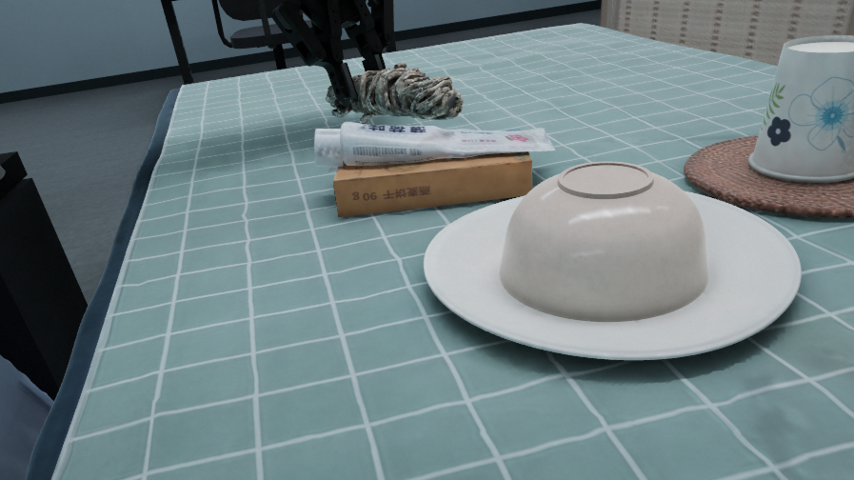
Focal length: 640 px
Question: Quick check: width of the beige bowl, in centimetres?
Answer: Just about 10.5 cm.

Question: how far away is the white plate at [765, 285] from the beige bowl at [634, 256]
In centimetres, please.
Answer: That's roughly 7.4 cm.

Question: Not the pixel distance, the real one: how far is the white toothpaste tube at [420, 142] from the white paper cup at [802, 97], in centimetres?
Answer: My estimate is 25.7 cm.

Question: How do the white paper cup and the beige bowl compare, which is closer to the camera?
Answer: The beige bowl is the nearer one.

